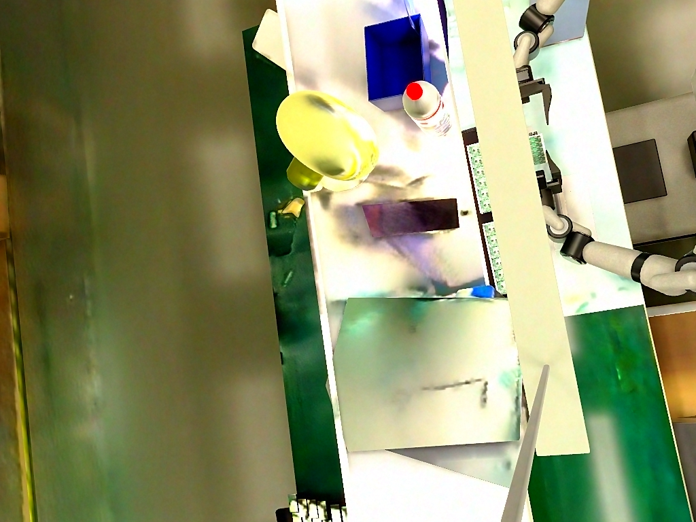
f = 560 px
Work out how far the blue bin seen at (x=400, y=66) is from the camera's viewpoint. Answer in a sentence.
It's 122.7 cm away.

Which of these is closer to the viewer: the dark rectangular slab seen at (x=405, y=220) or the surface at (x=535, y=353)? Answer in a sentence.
The surface at (x=535, y=353) is in front.

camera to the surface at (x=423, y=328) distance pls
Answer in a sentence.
Its depth is about 117.3 cm.

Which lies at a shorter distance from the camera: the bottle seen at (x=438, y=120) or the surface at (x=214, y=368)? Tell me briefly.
The bottle seen at (x=438, y=120).

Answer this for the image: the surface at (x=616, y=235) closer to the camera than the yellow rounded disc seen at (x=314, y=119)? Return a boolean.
false

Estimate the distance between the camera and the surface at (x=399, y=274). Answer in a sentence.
It's roughly 120.7 cm from the lens.

